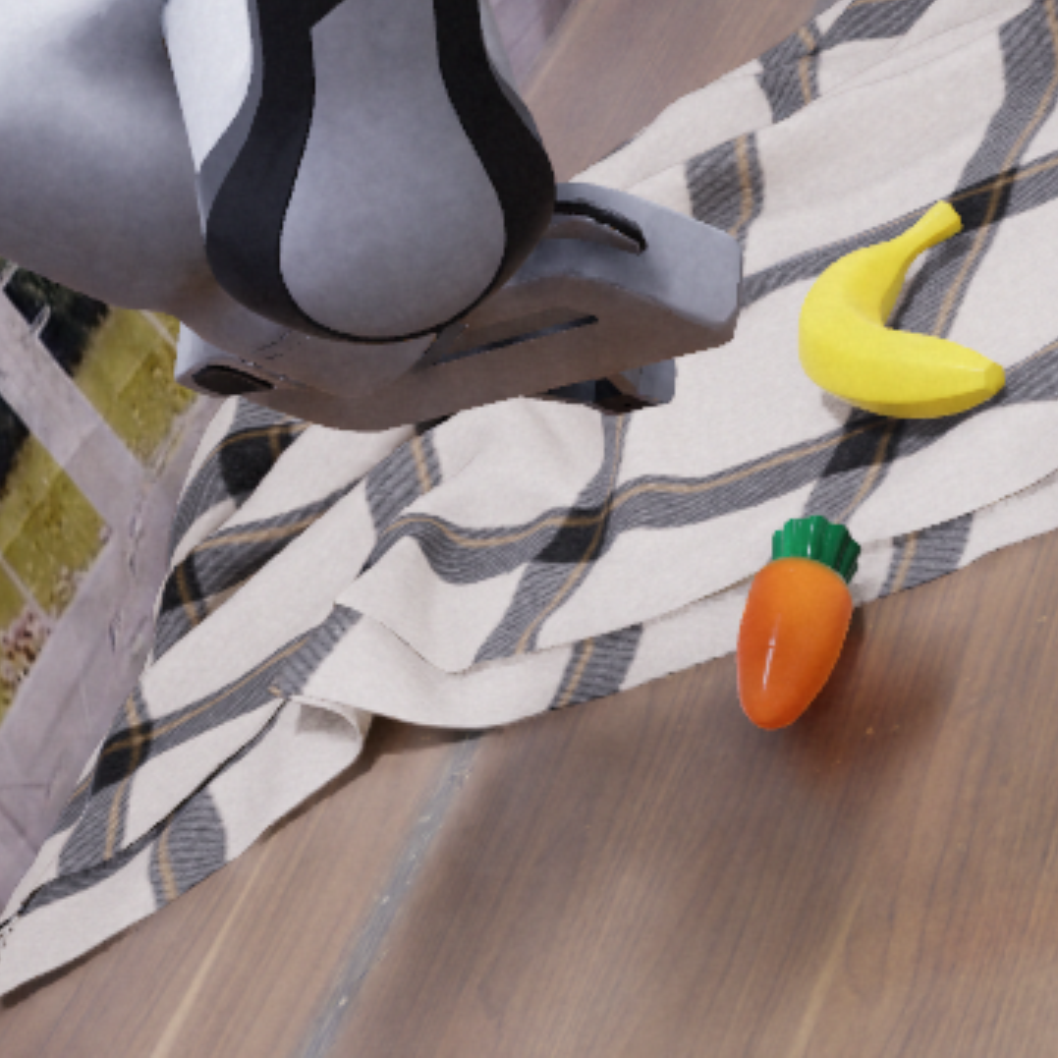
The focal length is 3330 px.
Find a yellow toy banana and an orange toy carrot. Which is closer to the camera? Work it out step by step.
Yellow toy banana: pixel (844, 313), depth ≈ 137.4 cm
Orange toy carrot: pixel (776, 667), depth ≈ 120.7 cm
Comparison: 120.7 < 137.4
Closer to the camera: orange toy carrot
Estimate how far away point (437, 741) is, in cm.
138.1
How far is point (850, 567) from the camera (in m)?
1.255
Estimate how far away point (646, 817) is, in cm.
123.3
